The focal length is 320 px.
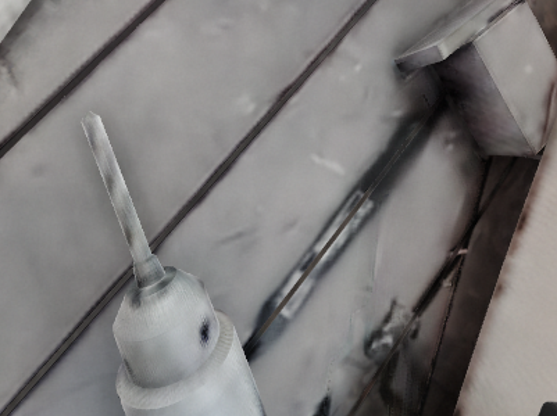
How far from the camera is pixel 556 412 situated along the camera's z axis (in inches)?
2.02

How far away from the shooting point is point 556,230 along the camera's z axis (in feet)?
0.591

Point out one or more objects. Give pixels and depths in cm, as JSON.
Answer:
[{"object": "electric drill", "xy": [179, 387], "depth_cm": 10.5}, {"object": "small metal bracket", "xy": [514, 54], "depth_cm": 17.0}]

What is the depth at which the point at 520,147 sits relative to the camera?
7.45 inches

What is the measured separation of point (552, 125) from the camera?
18.7 cm

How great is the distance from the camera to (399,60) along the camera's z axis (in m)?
0.173

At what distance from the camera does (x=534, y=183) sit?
7.45 inches

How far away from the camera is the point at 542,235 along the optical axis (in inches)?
7.26

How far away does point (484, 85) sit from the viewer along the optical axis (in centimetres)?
17.5
